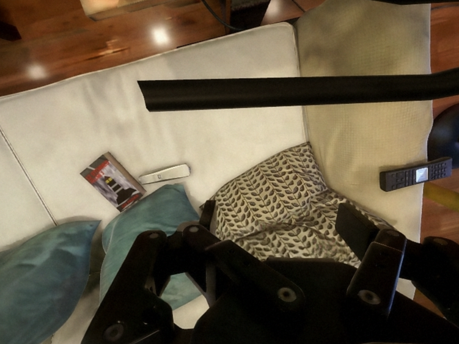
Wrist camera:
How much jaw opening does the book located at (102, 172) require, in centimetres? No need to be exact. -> That'd be about 11 centimetres.
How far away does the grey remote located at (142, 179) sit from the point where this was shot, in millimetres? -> Roughly 694 millimetres from the viewpoint.
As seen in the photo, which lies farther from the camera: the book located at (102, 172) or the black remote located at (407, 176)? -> The book, it's more distant.
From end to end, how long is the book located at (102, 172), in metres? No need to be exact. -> Around 0.17 metres long.
